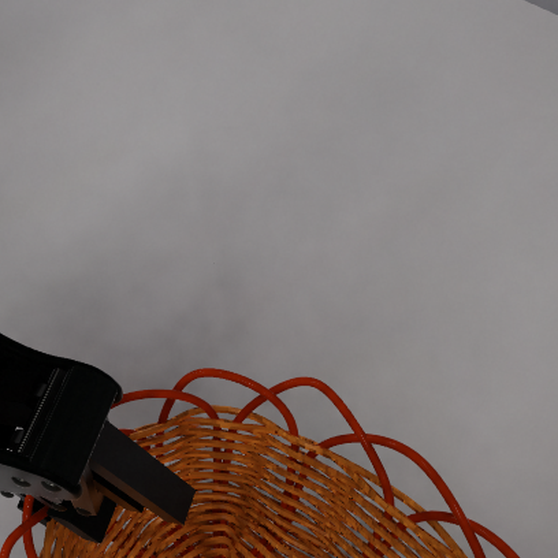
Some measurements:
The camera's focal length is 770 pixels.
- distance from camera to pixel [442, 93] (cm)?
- ~44.4 cm.
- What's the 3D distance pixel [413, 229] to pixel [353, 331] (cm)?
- ~6.7 cm.
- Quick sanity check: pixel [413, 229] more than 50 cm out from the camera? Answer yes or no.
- No.
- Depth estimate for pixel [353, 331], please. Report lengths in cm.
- ~36.4 cm.
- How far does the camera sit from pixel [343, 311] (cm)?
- ~37.0 cm.
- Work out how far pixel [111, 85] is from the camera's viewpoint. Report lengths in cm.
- ~44.7 cm.
